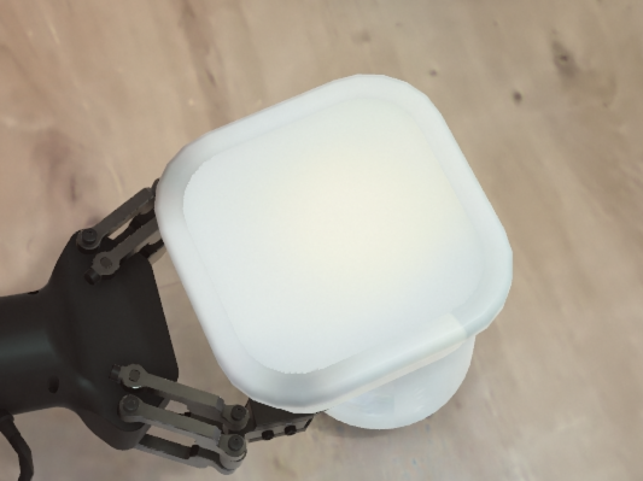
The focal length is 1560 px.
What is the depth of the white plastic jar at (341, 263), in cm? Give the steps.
True size ≈ 12.1 cm
Edge pixels: (201, 326), (487, 198)
Size in the image = sqrt((487 - 201)^2 + (326 - 198)^2) = 313 px
Distance = focal length * true size / size in the image = 1560 * 12.1 / 313 = 60.3 cm
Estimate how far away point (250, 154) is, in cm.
61.7
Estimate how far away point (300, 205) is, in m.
0.608
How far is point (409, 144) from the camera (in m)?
0.619
